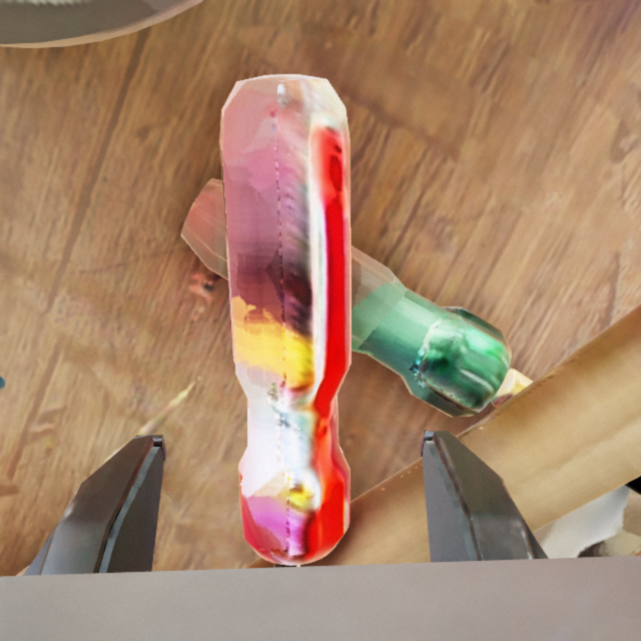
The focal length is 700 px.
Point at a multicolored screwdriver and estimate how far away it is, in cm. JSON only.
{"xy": [298, 280], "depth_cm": 13.2}
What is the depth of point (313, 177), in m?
0.129
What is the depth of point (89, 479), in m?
0.107
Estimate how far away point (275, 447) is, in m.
0.146
